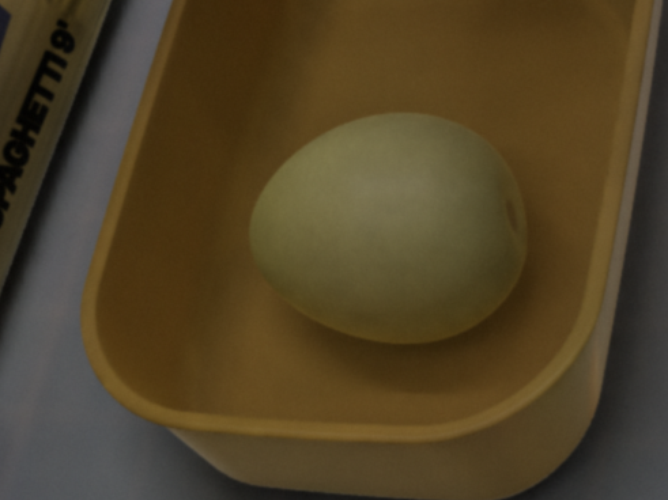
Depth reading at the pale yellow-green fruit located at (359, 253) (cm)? 52.6 cm
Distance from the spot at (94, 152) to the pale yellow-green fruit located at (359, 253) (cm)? 17.9 cm
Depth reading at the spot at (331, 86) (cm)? 64.6 cm
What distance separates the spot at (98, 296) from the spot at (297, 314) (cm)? 7.9 cm
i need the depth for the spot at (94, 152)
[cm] 67.1 cm
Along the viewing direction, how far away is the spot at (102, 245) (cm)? 55.4 cm
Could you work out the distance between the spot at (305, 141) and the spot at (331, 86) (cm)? 2.5 cm
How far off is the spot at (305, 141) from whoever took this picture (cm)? 63.6 cm
